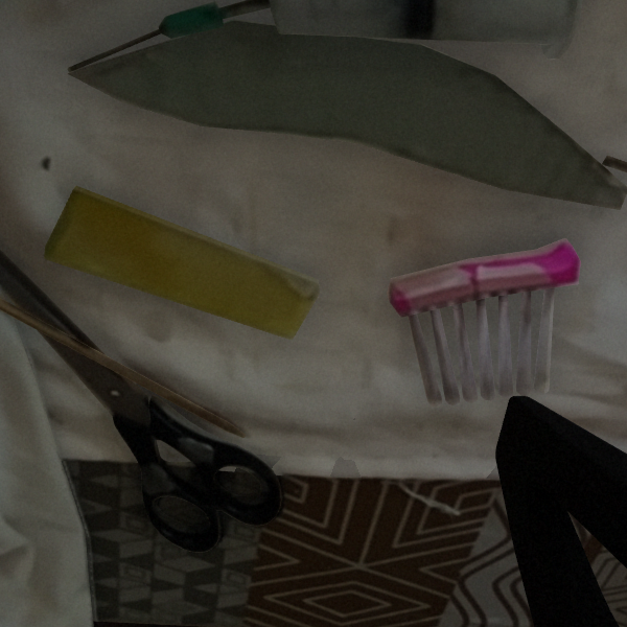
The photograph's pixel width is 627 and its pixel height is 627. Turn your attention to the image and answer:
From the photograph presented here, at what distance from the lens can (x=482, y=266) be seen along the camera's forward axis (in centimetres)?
24.5

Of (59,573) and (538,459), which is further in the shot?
(59,573)

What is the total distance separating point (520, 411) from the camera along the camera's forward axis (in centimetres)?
11.1

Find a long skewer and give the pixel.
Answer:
(14,309)

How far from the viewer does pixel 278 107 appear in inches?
8.46

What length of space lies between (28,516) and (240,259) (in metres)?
0.151

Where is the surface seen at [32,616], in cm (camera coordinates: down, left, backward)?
(15.2, 14.1, -33.2)

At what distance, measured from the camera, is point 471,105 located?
8.61 inches

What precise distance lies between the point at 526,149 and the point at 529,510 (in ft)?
0.499

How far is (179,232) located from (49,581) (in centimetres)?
19.3

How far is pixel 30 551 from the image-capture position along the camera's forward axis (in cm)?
29.7

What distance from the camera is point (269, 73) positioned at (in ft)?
0.687

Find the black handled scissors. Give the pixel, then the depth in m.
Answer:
(118, 393), 0.271 m

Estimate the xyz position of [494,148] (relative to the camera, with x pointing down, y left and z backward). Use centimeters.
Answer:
(-5.4, -5.9, -22.7)

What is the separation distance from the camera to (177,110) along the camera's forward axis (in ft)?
0.700

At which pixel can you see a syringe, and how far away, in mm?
[505,23], 191 mm

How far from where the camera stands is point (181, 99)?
8.33 inches

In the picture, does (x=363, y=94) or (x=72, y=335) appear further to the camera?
(x=72, y=335)

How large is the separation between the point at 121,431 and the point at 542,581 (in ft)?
0.683

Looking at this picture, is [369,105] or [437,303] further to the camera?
[437,303]

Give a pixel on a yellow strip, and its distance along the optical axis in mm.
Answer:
(217, 278), 246 mm
